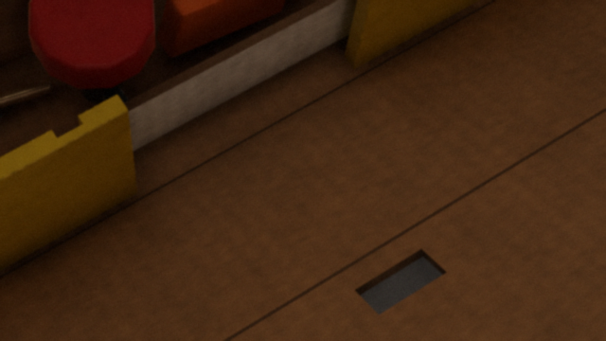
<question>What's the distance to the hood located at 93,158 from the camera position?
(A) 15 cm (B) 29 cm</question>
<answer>B</answer>
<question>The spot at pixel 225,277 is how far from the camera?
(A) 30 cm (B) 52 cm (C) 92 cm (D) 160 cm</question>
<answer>A</answer>
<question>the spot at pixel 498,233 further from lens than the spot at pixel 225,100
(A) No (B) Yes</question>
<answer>A</answer>
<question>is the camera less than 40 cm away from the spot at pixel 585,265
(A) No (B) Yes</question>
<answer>B</answer>
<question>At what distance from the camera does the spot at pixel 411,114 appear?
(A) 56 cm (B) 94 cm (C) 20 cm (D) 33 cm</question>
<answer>D</answer>
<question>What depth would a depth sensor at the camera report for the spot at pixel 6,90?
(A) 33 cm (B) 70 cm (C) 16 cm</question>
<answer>A</answer>
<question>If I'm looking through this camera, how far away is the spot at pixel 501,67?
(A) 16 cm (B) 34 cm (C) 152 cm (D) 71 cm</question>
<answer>B</answer>
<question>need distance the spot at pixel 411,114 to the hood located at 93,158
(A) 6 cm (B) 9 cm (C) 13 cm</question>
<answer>B</answer>
